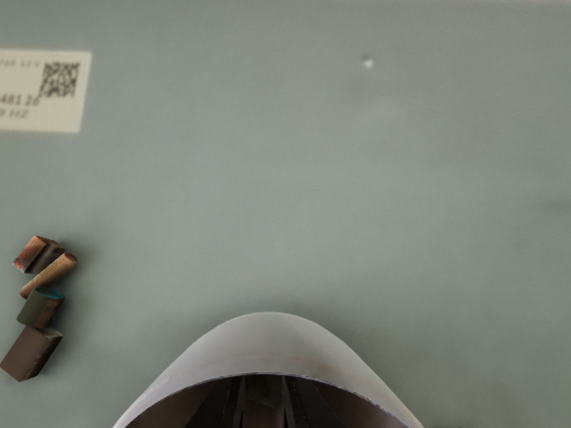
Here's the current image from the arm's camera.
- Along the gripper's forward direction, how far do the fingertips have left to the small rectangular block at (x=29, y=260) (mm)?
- 35 millimetres
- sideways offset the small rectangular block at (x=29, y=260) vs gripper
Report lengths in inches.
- 3.9 inches to the left
